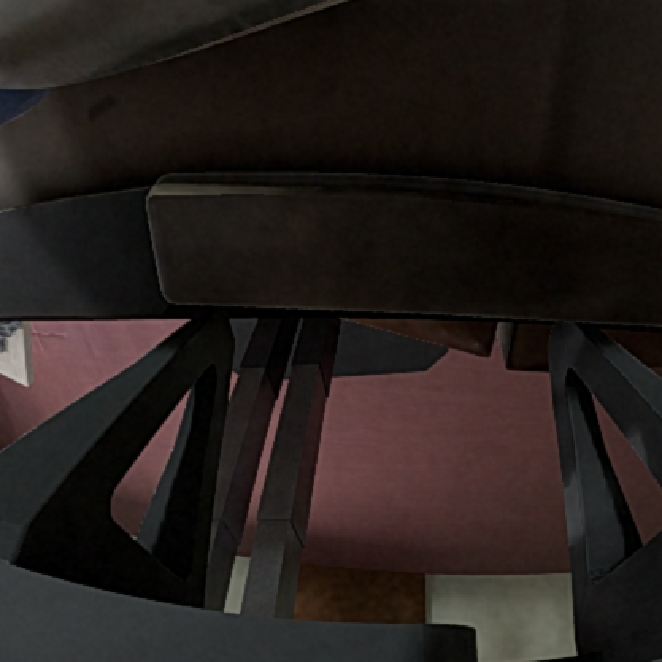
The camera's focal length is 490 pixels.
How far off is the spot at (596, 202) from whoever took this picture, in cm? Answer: The camera is 8.3 centimeters from the spot at (596, 202).
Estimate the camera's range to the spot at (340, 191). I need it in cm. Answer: I'd say 8.4 centimeters.
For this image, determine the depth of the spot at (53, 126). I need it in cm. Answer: I'd estimate 9.4 centimeters.
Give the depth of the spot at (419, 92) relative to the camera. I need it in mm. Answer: 83 millimeters, roughly.
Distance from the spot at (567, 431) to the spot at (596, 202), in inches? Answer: I'd say 2.0 inches.
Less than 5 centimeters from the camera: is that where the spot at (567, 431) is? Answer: nope
